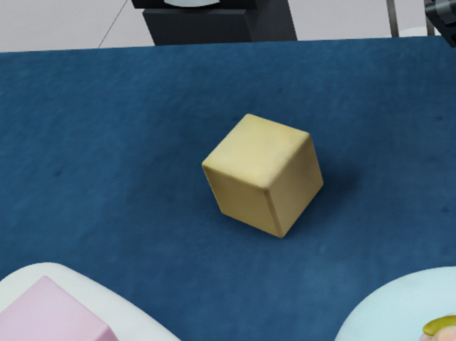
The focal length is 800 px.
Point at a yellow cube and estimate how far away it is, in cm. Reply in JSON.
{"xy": [256, 183], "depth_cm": 67.7}
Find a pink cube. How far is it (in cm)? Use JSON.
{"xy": [52, 337], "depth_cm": 47.8}
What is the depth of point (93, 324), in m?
0.48
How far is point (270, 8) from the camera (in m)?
1.08
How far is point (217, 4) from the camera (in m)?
1.00
